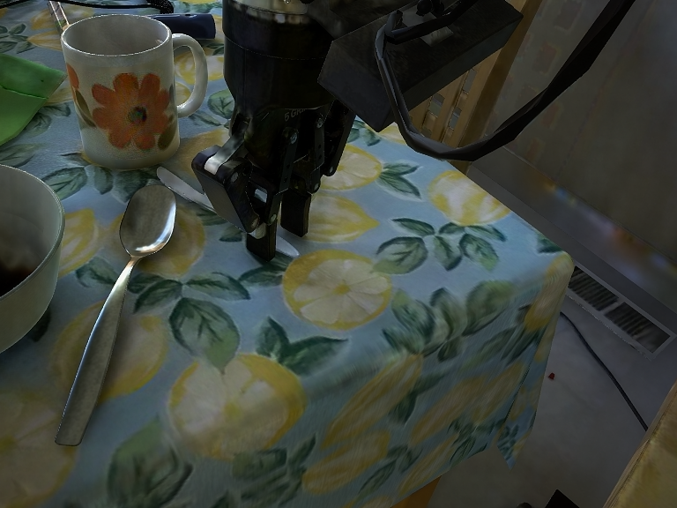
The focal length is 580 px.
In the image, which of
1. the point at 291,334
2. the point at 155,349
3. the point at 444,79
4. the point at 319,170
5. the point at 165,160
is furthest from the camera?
the point at 165,160

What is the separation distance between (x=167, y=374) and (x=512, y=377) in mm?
334

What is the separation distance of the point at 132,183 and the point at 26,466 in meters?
0.246

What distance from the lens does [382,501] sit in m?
0.557

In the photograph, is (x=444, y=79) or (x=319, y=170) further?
(x=319, y=170)

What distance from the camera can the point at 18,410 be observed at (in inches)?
12.05

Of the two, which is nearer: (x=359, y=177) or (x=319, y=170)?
(x=319, y=170)

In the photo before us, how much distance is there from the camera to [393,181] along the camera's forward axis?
508mm

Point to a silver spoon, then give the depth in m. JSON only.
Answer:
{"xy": [149, 238], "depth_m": 0.416}

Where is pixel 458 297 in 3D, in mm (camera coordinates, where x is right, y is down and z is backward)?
(83, 30, -411)

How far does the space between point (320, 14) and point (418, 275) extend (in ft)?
0.681

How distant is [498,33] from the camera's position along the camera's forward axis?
306 millimetres

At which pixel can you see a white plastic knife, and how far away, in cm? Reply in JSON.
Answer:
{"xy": [172, 179], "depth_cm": 47.0}

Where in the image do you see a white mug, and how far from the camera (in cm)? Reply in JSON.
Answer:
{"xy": [138, 71], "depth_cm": 42.8}

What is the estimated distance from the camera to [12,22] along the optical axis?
666 mm

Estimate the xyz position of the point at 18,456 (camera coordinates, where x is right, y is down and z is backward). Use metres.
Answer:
(-0.164, 0.104, -0.287)

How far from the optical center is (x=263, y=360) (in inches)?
13.82

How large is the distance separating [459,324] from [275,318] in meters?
0.124

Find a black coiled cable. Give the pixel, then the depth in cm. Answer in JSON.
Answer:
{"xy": [167, 10], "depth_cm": 70.5}

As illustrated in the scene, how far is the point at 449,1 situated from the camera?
276 mm

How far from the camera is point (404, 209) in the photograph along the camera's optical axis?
479 millimetres
